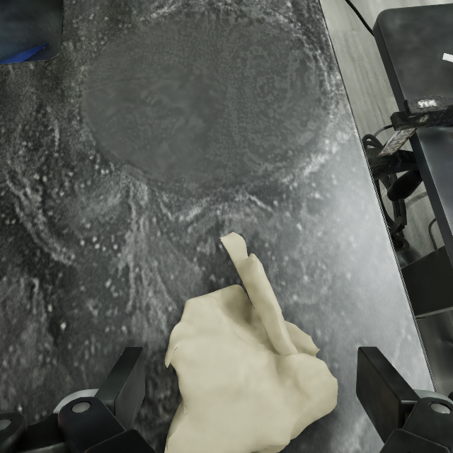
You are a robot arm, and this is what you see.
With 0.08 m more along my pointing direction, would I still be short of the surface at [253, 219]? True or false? false
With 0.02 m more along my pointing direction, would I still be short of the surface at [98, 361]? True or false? false
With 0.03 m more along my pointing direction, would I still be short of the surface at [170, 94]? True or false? true
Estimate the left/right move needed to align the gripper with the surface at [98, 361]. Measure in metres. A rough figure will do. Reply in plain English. My estimate is 0.07 m to the left.
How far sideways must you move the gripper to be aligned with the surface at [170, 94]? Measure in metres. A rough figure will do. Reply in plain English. Approximately 0.04 m to the left.
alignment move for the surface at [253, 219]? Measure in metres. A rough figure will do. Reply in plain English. About 0.00 m to the right and 0.06 m up.
